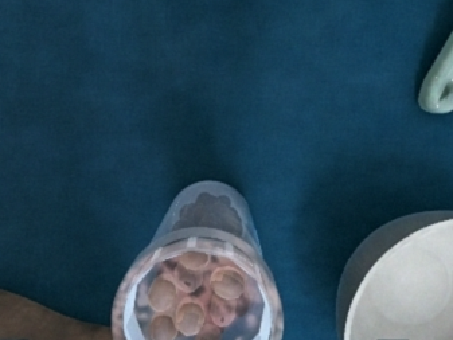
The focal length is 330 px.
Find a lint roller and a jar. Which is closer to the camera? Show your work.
Lint roller: pixel (440, 92), depth ≈ 19.0 cm
Jar: pixel (180, 337), depth ≈ 11.7 cm
Compare the depths: 11.7 < 19.0
Closer: jar
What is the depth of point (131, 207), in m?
0.209
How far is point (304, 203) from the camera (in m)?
0.209
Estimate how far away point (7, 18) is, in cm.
20.1
